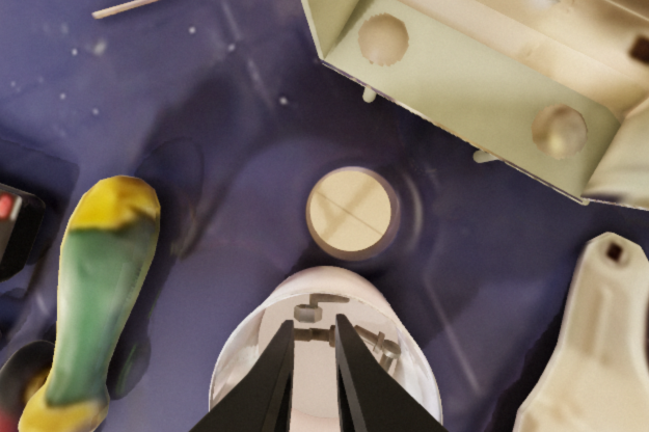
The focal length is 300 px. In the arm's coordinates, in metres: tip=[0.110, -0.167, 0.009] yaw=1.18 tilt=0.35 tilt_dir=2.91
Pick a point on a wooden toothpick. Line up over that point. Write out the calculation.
Wooden toothpick: pixel (108, 11)
Where the gripper would land: (316, 321)
Gap right in the image ~ -0.092 m
Gap up in the image ~ 0.129 m
Image right, in the arm's axes = (cos(yaw), sin(yaw)) = (cos(1.18), sin(1.18)) = (0.381, 0.925)
Image up, in the arm's axes = (-sin(yaw), cos(yaw)) = (-0.925, 0.381)
Move = gap right * image right + gap up * image up = -0.092 * (0.381, 0.925) + 0.129 * (-0.925, 0.381) = (-0.154, -0.036) m
New position = tip + move = (0.110, -0.167) + (-0.154, -0.036) = (-0.044, -0.203) m
Length of the move = sqrt((-0.154)**2 + (-0.036)**2) = 0.158 m
Lined up to begin with (within 0.02 m)? 0.158 >= 0.02, so no
